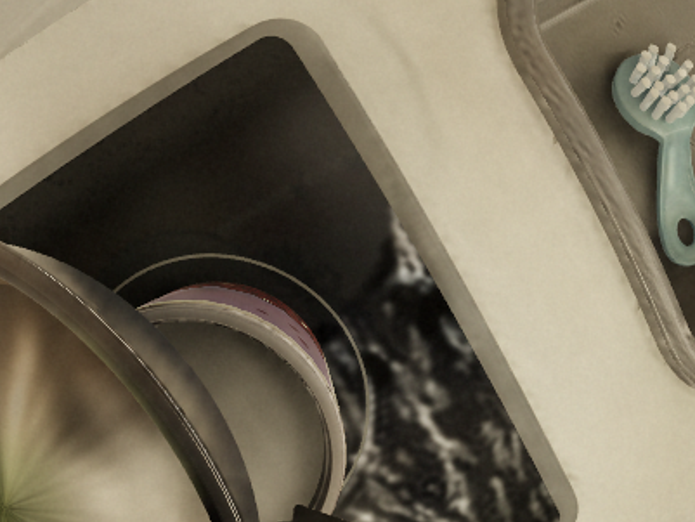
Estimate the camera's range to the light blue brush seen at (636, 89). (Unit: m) It's about 0.237 m away.
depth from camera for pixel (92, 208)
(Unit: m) I'd estimate 0.168 m.
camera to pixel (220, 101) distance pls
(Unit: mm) About 170 mm from the camera.
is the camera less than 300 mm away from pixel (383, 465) Yep.
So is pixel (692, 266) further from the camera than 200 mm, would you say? Yep.
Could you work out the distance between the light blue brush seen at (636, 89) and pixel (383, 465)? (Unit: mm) Close to 185 mm.
